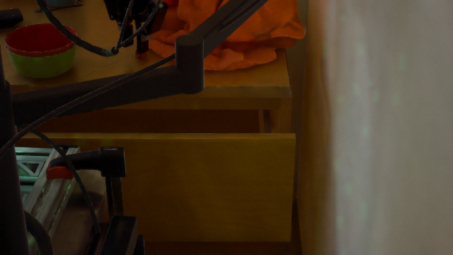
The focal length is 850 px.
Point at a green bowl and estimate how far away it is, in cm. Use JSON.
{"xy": [42, 63], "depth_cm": 138.2}
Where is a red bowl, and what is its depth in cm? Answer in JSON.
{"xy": [49, 45], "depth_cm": 148.2}
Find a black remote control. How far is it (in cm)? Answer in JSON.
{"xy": [15, 18], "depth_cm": 157.7}
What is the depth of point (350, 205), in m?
1.158
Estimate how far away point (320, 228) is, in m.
1.555
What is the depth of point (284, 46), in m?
1.514
